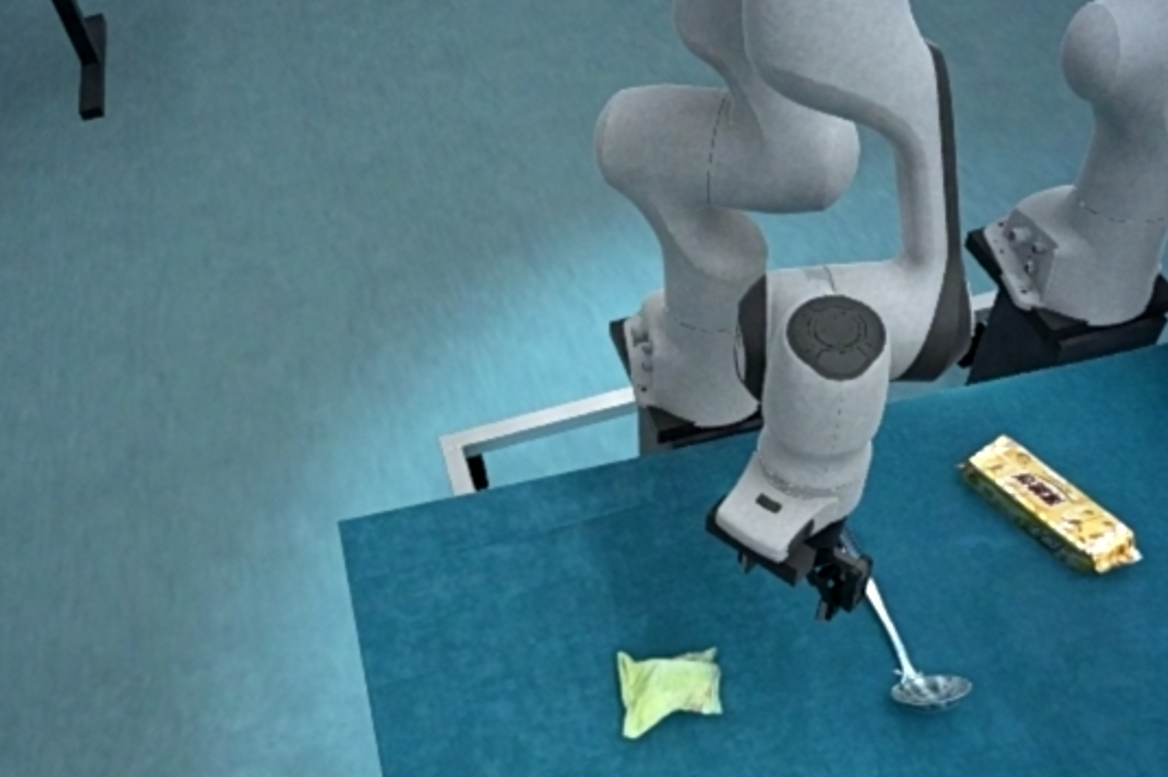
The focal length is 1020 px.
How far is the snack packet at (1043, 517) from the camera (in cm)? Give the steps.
True size ≈ 6.9 cm
Edges: (1029, 536), (1070, 484)
Size in the image = √((1070 - 1029)² + (536 - 484)²) = 66 px
Depth = focal length × true size / size in the image = 1020 × 6.9 / 66 = 106.6 cm
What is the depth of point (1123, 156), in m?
1.10
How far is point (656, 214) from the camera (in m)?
1.03
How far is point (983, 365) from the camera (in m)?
1.44
